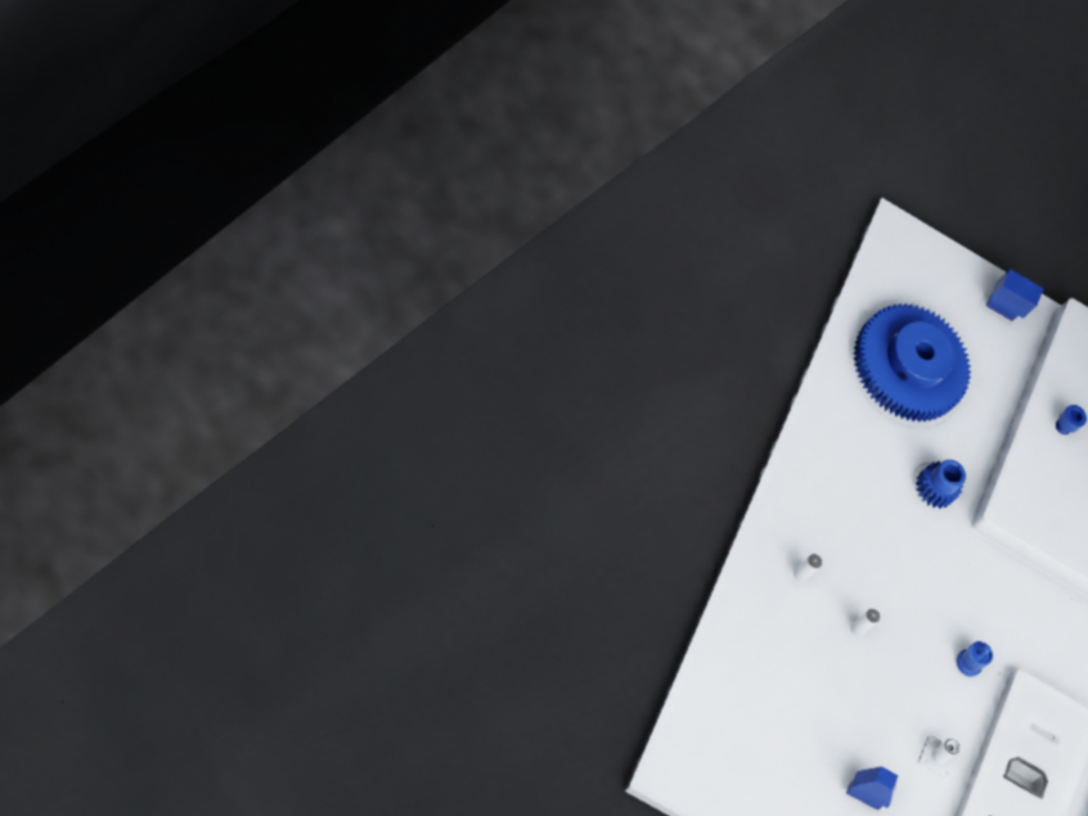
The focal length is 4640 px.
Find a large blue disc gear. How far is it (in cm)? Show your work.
Position in the image: (927, 382)
Edges: (868, 320), (954, 405)
Apparent size = √((954 − 868)² + (405 − 320)²) = 121 px
Real size ≈ 6.3 cm
Distance from the camera = focal length × real size ÷ apparent size = 4640 × 6.3 ÷ 121 = 241.6 cm
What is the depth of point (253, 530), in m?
2.22
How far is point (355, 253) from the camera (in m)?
3.22
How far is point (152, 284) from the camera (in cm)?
312.5
